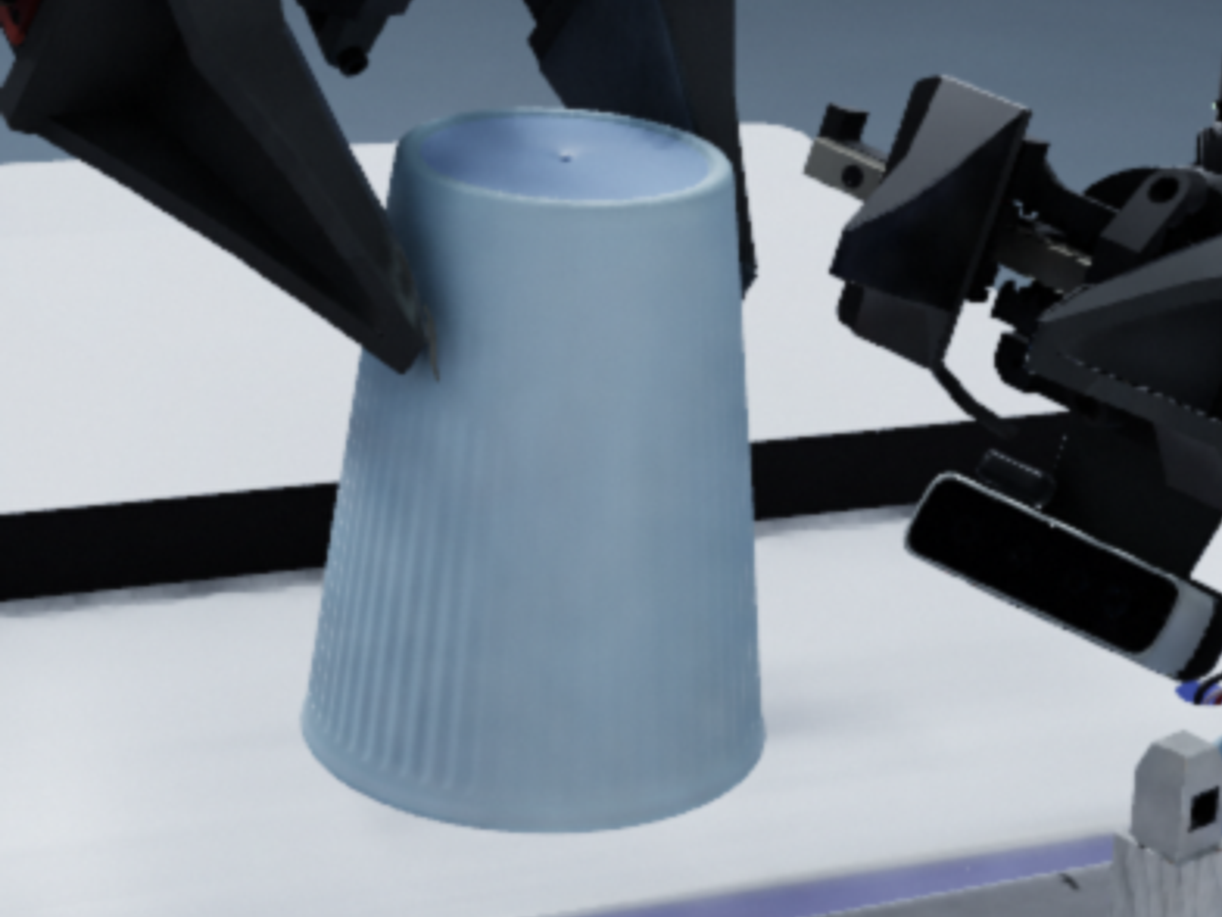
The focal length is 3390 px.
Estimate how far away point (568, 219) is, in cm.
54.0
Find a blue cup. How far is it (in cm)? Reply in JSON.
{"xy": [472, 503], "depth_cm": 55.3}
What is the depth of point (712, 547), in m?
0.57
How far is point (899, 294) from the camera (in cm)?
69.6
